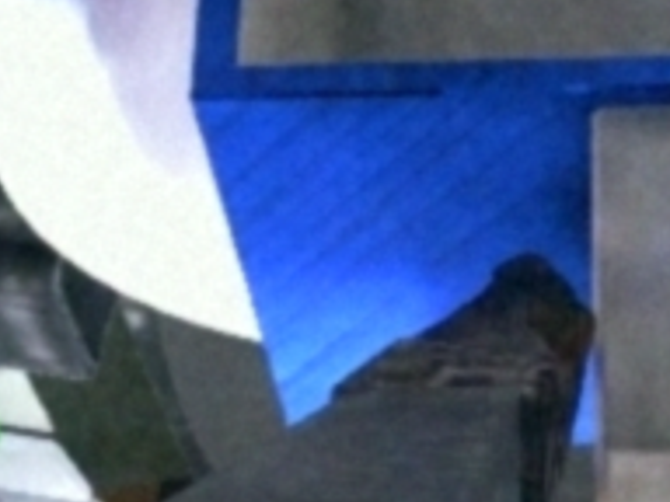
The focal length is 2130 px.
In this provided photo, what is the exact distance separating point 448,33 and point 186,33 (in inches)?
1.06

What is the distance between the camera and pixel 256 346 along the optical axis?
0.502 m

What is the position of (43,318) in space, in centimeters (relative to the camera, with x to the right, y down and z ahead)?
(-5.1, 1.2, 37.6)

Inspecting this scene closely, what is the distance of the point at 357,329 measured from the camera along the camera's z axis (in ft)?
0.555

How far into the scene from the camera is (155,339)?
0.504 metres

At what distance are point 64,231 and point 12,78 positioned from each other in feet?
0.089

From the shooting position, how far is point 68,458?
3.264 feet

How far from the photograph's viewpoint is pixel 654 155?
0.137 meters

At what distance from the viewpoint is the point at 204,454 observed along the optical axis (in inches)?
22.25

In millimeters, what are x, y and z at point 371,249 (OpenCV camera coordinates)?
(3, 0, 158)

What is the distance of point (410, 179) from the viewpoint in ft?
0.488

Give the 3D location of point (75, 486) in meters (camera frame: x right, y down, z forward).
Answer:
(-0.121, 0.110, 1.008)

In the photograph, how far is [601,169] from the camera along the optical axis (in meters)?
0.137

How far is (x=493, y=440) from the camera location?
11.5cm
